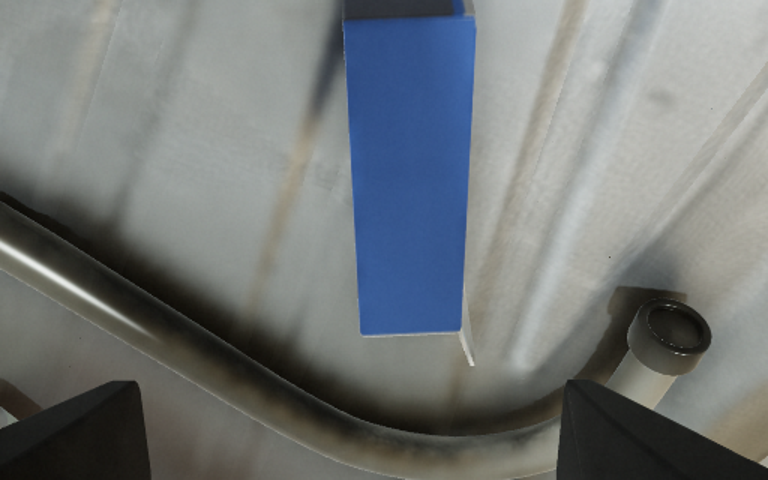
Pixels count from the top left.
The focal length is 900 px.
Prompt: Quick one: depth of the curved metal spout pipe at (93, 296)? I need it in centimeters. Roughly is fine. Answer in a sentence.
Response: The distance between the camera and the curved metal spout pipe at (93, 296) comes out to 20 cm.

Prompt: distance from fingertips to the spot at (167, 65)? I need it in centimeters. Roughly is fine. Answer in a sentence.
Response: The spot at (167, 65) is located 10 cm from the end effector's fingertips.

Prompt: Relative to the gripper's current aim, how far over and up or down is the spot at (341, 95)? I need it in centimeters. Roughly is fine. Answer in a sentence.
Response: Relative to where the gripper currently aims, the spot at (341, 95) lies 1 cm to the left and 1 cm up.

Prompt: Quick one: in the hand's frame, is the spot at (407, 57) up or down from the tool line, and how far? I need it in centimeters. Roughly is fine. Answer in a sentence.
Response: The up/down move of the end effector in its own frame that lines it up with the spot at (407, 57) is 3 cm up.

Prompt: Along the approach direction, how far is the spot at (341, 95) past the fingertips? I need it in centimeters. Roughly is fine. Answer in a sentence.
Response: To be level with the spot at (341, 95), the gripper must still advance 10 cm.

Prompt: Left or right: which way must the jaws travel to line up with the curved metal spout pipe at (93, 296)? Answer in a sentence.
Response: The curved metal spout pipe at (93, 296) lies to the gripper's left.

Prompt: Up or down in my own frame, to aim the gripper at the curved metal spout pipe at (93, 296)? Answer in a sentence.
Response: To aim directly at the curved metal spout pipe at (93, 296), the end effector must shift, in its own frame, down.

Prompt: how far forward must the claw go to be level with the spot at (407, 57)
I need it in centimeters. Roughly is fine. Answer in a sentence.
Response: In the pointing direction, the distance still to close between the jaws and the spot at (407, 57) is 4 cm.

